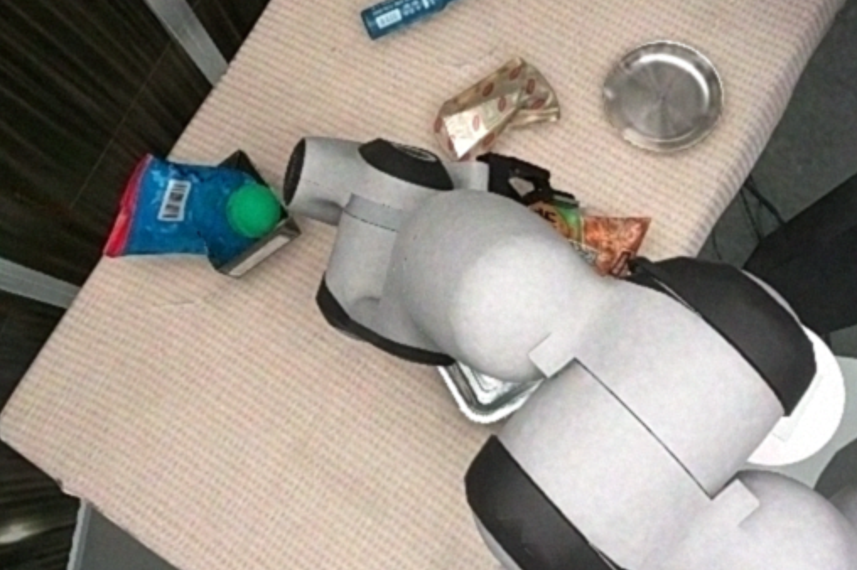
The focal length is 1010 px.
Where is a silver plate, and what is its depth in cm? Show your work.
Pixel: (662, 100)
Opposite edges: (604, 96), (723, 96)
Size in pixels = 723 - 604 = 119 px
True size ≈ 13.8 cm
Distance = focal length × true size / size in pixels = 1010 × 13.8 / 119 = 117.1 cm
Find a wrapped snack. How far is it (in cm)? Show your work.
Pixel: (468, 132)
Opposite edges: (436, 138), (548, 82)
Size in pixels = √((548 - 436)² + (138 - 82)²) = 125 px
True size ≈ 15.3 cm
Distance = focal length × true size / size in pixels = 1010 × 15.3 / 125 = 123.6 cm
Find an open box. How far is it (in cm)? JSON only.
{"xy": [284, 236], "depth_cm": 120.5}
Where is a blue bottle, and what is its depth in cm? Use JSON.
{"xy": [375, 17], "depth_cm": 124.5}
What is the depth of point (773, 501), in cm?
54.9
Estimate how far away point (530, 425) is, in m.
0.56
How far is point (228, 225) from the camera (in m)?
1.19
